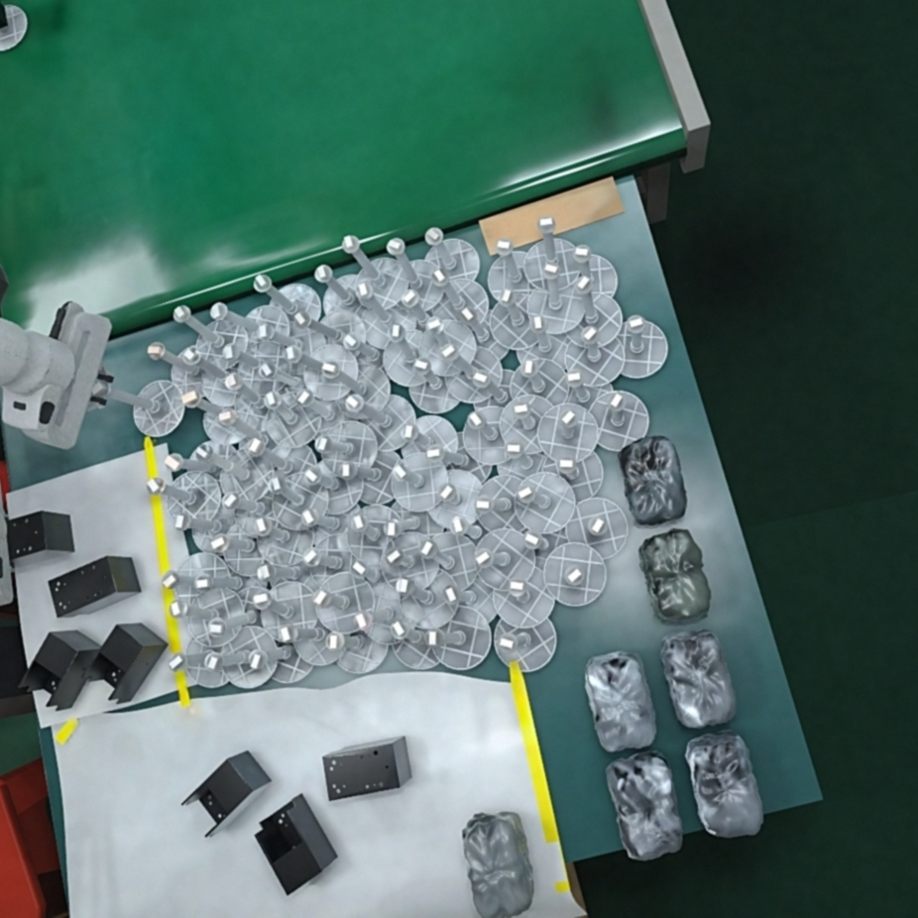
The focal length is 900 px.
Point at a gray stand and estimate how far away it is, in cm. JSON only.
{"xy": [160, 398], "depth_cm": 150.0}
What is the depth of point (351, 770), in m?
1.308
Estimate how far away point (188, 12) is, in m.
1.681
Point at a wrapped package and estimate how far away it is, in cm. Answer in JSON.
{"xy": [490, 866], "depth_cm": 123.6}
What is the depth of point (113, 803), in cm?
143.3
